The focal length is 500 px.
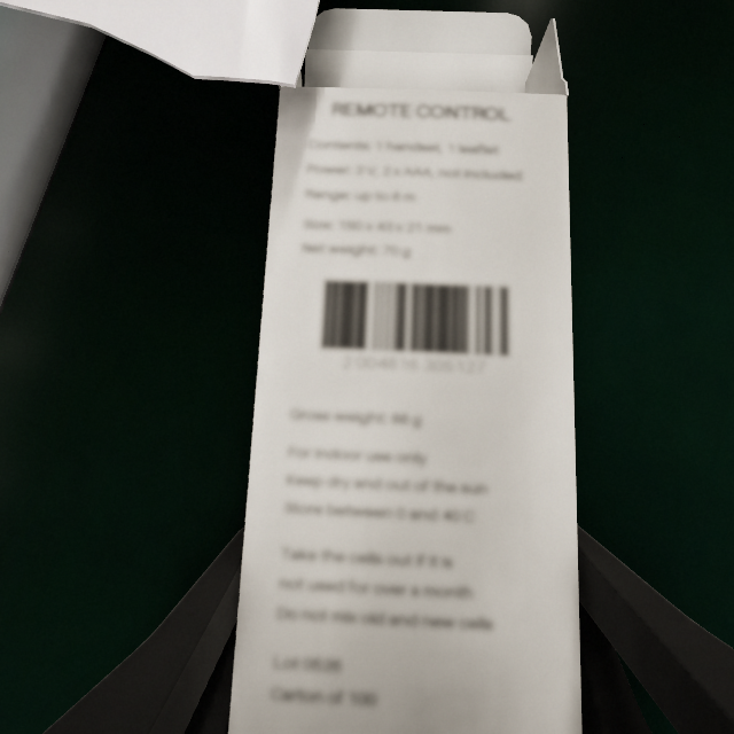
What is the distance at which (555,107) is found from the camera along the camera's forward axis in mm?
103

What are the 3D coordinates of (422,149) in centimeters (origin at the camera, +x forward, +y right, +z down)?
(10.2, 1.1, -4.4)

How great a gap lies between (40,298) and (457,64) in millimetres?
125

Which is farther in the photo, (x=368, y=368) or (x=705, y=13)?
(x=705, y=13)

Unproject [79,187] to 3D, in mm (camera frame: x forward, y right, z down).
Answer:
(134, -77, -48)

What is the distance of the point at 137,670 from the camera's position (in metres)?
0.07

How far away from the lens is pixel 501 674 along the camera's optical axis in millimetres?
86

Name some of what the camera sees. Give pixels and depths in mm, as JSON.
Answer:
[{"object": "white box", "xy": [380, 418], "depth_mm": 93}]

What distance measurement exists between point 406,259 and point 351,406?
0.03 metres

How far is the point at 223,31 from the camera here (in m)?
0.08

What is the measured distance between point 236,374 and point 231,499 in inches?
1.20

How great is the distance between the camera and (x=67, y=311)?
0.13 meters

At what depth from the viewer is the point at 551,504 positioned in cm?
9.0

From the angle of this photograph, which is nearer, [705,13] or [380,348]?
[380,348]

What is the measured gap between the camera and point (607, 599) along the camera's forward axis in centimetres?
8.0

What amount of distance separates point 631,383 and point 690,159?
0.06 metres

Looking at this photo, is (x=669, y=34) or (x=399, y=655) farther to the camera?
(x=669, y=34)

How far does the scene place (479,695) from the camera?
0.280 feet
